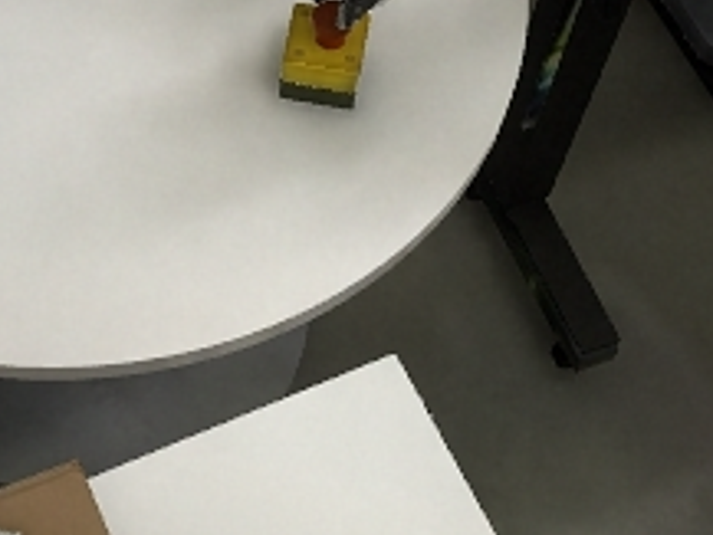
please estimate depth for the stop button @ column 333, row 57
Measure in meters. 1.34 metres
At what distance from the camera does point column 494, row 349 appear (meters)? 2.12 metres
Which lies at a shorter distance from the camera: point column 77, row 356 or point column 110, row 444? point column 77, row 356
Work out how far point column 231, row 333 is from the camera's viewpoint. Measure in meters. 1.25 metres
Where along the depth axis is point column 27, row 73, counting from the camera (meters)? 1.36 metres
